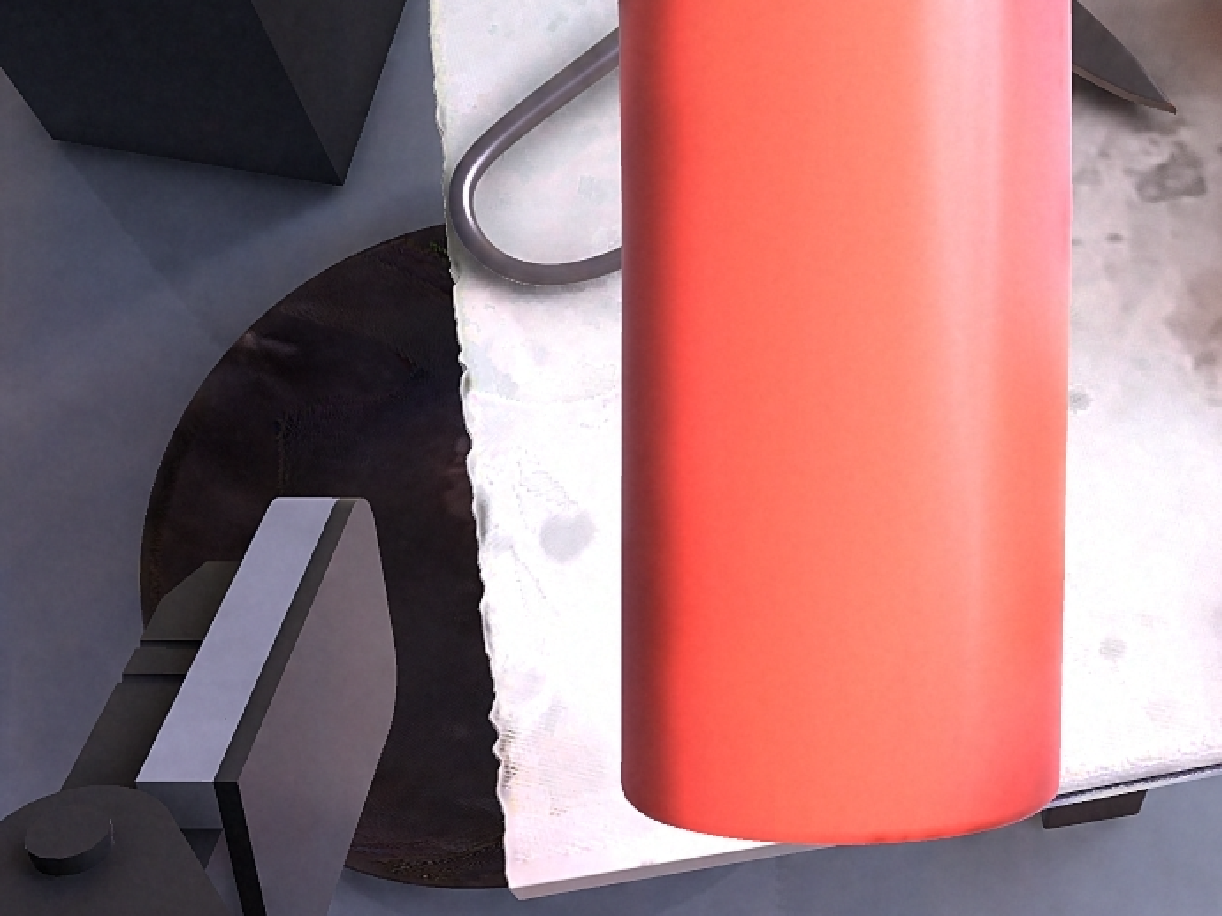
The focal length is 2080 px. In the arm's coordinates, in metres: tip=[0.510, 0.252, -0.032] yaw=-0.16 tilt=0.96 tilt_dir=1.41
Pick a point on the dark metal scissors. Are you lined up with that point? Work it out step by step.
Dark metal scissors: pixel (467, 177)
Where the gripper would land, going straight down: (854, 675)
Offset right in the image ≈ -0.074 m
Offset up in the image ≈ 0.133 m
Image right, in the arm's axes = (cos(yaw), sin(yaw)) = (cos(-0.16), sin(-0.16)) = (0.987, -0.159)
Image up, in the arm's axes = (-sin(yaw), cos(yaw)) = (0.159, 0.987)
Move = offset right × image right + offset up × image up = -0.074 × (0.987, -0.159) + 0.133 × (0.159, 0.987) = (-0.052, 0.143) m
Target = tip + move = (0.510, 0.252) + (-0.052, 0.143) = (0.458, 0.395) m
Length of the move = √((-0.052)² + 0.143²) = 0.152 m
Lined up (within 0.02 m)? 0.152 ≥ 0.02, so no
